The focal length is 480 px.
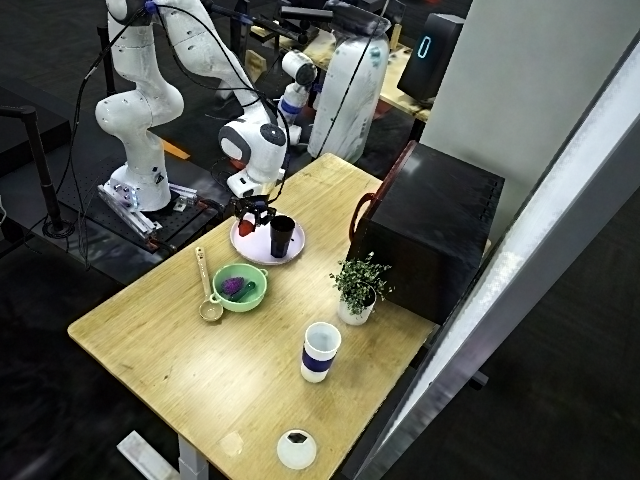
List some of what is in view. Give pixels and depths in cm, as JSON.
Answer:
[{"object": "white cup", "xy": [322, 355], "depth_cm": 115.8}, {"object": "beige spoon", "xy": [210, 309], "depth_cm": 137.1}, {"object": "black cup", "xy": [278, 241], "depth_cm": 149.1}, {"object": "green plant", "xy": [361, 301], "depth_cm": 131.5}, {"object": "light green bowl", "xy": [243, 272], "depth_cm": 146.5}]

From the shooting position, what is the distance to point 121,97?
4.344 feet

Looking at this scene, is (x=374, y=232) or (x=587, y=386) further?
(x=587, y=386)

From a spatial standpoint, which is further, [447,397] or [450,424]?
[450,424]

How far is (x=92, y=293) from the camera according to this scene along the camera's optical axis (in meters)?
2.320

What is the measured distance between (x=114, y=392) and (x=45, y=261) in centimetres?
84.6

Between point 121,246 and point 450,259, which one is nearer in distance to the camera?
point 450,259

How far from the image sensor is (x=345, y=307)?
1381 millimetres

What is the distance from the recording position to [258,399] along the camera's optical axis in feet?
3.954

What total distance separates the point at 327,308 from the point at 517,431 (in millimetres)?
1311

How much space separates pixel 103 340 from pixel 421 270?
86.7 centimetres

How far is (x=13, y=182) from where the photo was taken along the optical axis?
164.5cm

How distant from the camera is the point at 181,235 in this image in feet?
5.283

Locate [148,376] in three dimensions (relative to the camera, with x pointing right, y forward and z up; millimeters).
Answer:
(-427, 1202, -340)

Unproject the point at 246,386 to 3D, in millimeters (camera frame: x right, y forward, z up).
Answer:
(-186, 1225, -372)

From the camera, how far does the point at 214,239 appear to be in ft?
5.168

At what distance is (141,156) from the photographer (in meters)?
1.446

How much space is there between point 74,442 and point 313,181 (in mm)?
1347
